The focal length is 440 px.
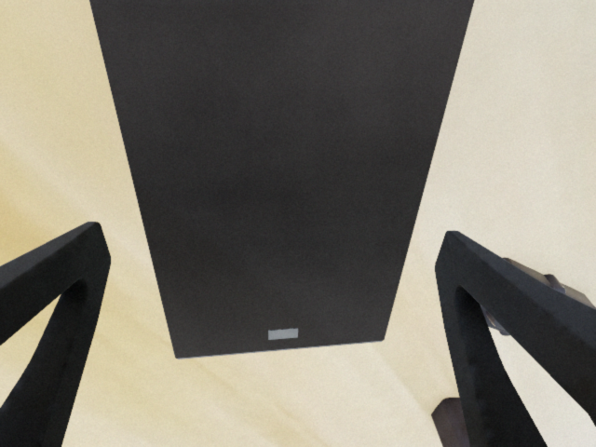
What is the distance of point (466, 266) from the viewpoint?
0.332 ft

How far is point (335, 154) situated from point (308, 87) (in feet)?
0.07

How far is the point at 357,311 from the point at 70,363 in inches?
4.15

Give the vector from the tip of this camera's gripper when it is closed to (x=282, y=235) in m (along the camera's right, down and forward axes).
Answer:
(0.001, -0.002, 0.026)

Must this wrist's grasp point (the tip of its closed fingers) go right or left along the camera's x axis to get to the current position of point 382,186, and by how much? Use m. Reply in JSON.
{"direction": "right", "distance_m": 0.032}

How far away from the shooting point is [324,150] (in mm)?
124

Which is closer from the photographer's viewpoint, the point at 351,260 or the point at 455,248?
the point at 455,248

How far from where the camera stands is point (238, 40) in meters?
0.10

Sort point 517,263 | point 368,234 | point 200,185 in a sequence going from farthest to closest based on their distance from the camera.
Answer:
1. point 517,263
2. point 368,234
3. point 200,185

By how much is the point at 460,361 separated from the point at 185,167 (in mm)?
88

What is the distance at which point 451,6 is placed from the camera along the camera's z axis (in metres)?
0.10

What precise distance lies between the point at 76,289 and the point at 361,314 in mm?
107

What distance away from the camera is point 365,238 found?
5.84 inches

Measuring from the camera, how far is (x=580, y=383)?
65mm

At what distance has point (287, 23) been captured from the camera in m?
0.10

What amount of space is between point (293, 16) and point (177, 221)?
6.8 cm

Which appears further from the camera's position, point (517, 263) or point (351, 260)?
point (517, 263)

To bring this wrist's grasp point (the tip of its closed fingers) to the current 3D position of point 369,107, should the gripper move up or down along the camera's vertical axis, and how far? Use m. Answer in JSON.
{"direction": "up", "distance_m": 0.037}

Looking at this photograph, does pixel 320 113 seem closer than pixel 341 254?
Yes

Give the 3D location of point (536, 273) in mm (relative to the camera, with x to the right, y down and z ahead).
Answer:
(164, 34, 299)

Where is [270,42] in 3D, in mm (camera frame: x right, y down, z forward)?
(-7, -43, 104)

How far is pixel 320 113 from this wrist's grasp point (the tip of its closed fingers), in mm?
37

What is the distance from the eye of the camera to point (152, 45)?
10.1 centimetres

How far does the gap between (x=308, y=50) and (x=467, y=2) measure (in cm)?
3.9

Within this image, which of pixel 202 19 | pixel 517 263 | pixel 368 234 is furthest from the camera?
pixel 517 263

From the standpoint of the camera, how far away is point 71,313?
10.2cm

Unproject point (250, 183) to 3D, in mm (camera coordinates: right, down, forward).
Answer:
(-14, -12, 128)
